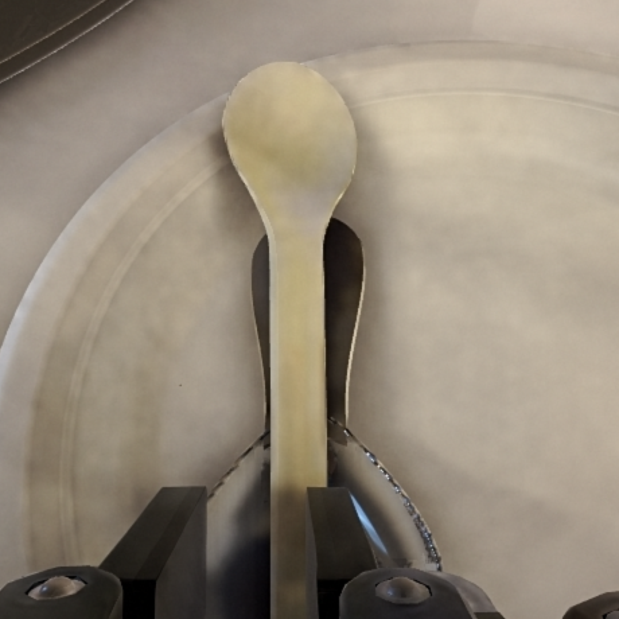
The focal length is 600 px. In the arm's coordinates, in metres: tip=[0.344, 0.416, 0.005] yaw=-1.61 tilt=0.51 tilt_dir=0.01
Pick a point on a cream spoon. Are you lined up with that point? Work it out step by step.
Cream spoon: pixel (279, 129)
Spot straight below the gripper: (261, 570)
Error right in the image ≈ 0.004 m
Error up in the image ≈ 0.111 m
Image right, in the arm's axes = (cos(yaw), sin(yaw)) = (cos(-1.61), sin(-1.61)) = (-0.039, -0.999)
Image up, in the arm's axes = (-sin(yaw), cos(yaw)) = (0.999, -0.039)
Move = error right × image right + error up × image up = 0.004 × (-0.039, -0.999) + 0.111 × (0.999, -0.039) = (0.111, -0.008) m
Target = tip + move = (0.344, 0.416) + (0.111, -0.008) = (0.455, 0.408) m
Length of the move = √(0.111² + (-0.008)²) = 0.111 m
Lined up (within 0.02 m)? 0.111 ≥ 0.02, so no
